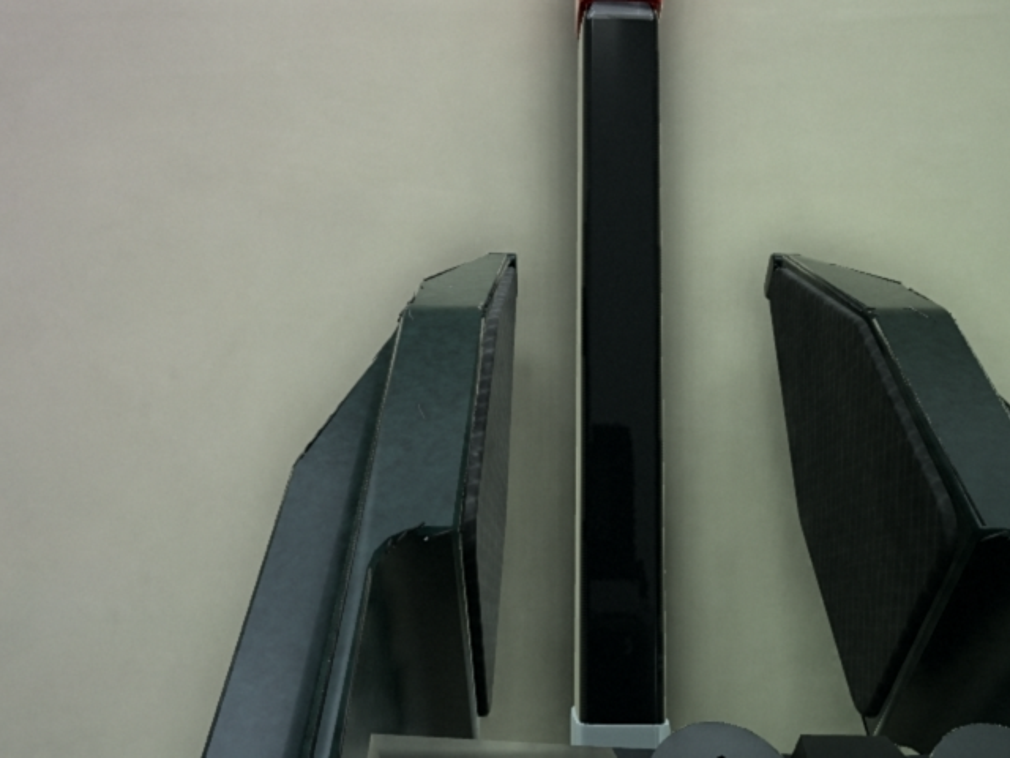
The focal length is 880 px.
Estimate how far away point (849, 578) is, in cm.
7.9
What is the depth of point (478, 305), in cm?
7.8
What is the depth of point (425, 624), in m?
0.065
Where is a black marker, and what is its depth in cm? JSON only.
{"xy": [625, 618], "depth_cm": 9.9}
